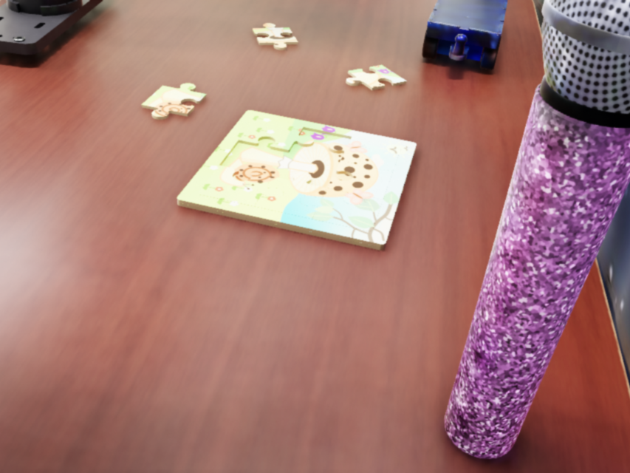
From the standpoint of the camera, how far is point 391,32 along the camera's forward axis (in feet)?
2.518

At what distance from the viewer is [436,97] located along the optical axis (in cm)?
64.1

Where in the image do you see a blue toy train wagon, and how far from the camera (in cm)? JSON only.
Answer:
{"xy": [445, 34], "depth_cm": 67.8}

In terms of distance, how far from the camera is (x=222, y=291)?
1.323 feet

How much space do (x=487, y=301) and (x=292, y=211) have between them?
0.686 feet

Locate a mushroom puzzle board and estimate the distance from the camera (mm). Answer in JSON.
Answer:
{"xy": [318, 162], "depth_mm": 523}

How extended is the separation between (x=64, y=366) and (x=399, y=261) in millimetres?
206

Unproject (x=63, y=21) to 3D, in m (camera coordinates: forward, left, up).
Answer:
(0.657, 0.238, 0.204)

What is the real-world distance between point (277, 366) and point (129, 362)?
7.6 cm

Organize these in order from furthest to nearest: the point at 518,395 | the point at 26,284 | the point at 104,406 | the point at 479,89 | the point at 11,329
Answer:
1. the point at 479,89
2. the point at 26,284
3. the point at 11,329
4. the point at 104,406
5. the point at 518,395

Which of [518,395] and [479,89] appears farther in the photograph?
[479,89]

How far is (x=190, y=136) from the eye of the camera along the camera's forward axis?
547 millimetres

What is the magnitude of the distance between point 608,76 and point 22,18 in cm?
60.1

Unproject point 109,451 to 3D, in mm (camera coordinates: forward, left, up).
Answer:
(312, 92, -97)

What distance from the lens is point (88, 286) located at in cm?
39.8

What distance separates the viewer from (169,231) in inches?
17.53

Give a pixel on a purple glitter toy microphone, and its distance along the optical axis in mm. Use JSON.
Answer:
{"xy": [560, 155], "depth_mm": 225}

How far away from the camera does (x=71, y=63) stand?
637 mm

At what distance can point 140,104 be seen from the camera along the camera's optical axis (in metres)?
0.583

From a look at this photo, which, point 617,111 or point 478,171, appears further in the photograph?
point 478,171
